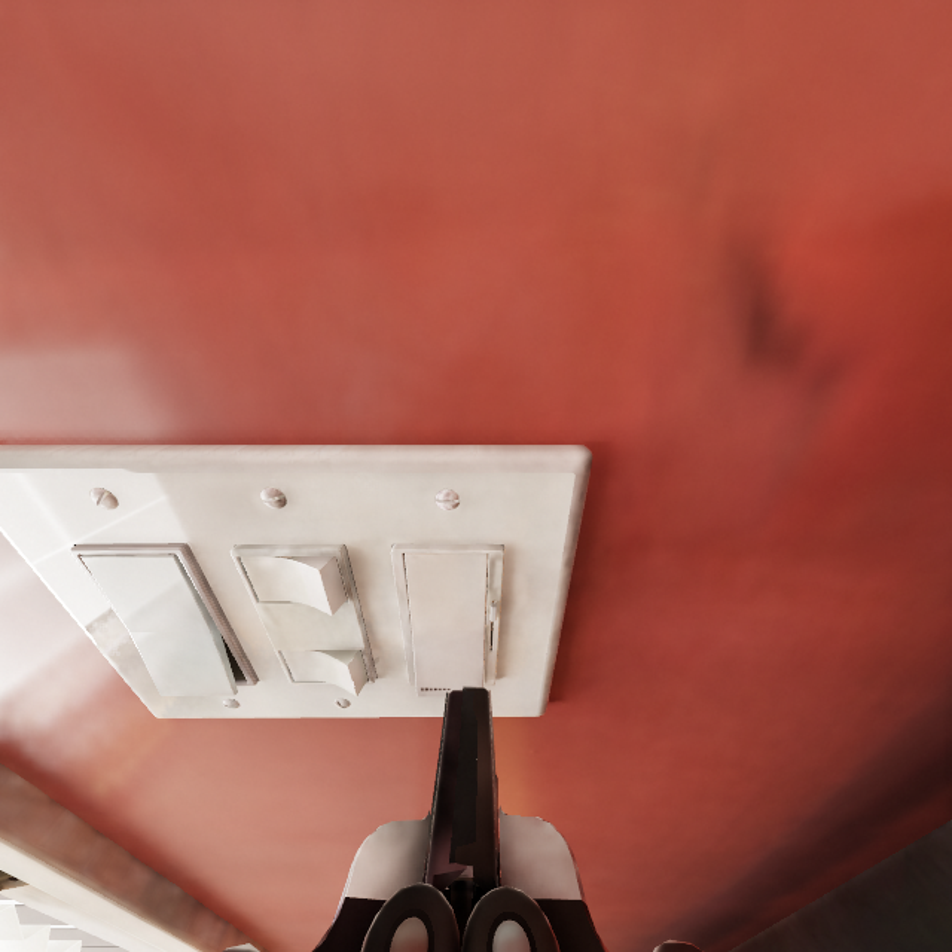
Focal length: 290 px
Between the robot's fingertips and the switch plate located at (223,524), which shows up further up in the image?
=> the switch plate located at (223,524)
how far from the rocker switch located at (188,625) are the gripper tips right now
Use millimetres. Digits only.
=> 95
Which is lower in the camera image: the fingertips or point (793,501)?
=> the fingertips
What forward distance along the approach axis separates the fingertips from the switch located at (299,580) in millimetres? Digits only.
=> 10
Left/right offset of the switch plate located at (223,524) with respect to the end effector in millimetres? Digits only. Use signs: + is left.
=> +69
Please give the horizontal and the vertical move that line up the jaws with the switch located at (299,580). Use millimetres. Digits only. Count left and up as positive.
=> (+51, +34)
